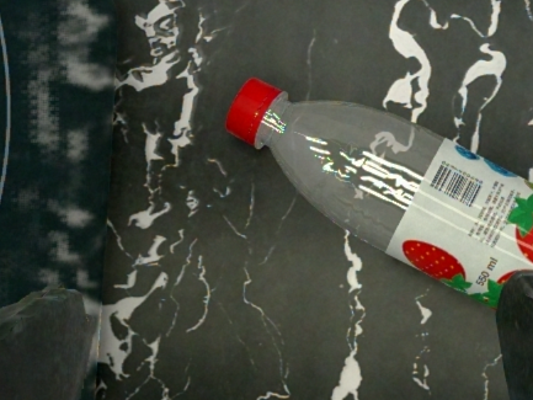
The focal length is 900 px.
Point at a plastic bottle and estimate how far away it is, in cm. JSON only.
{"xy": [460, 201], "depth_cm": 41.6}
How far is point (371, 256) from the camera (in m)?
0.48
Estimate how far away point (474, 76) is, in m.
0.49
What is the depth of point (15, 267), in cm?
33.7
